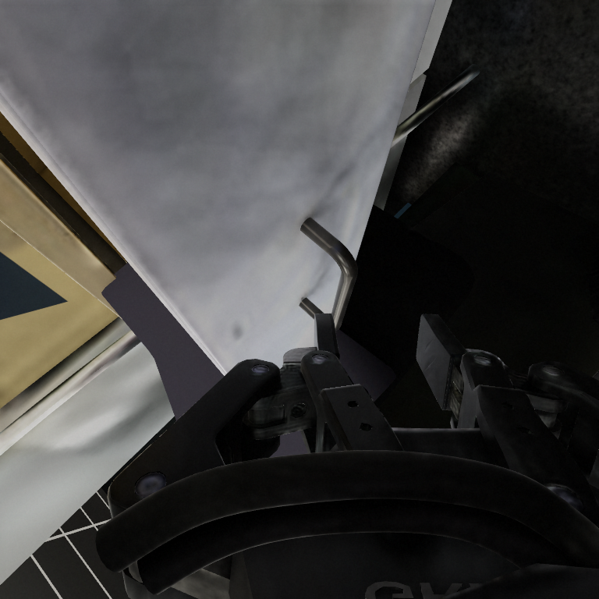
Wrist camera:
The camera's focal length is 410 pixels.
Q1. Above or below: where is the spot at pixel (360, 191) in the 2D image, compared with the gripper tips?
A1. In the 2D image, the spot at pixel (360, 191) is above the gripper tips.

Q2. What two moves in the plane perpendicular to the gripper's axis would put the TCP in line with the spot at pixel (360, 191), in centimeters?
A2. Shift 0.3 cm right and 5.0 cm up.

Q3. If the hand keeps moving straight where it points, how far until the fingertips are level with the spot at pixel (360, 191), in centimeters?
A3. About 8.0 cm, forward only.

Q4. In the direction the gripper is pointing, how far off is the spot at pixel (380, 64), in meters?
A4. I'd say 0.014 m.

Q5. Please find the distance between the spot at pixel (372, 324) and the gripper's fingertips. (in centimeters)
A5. roughly 40.8 cm

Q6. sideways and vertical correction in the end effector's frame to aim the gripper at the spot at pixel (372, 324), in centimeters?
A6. You'd move 7.1 cm right and 16.4 cm down.

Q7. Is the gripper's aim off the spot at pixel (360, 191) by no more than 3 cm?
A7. no

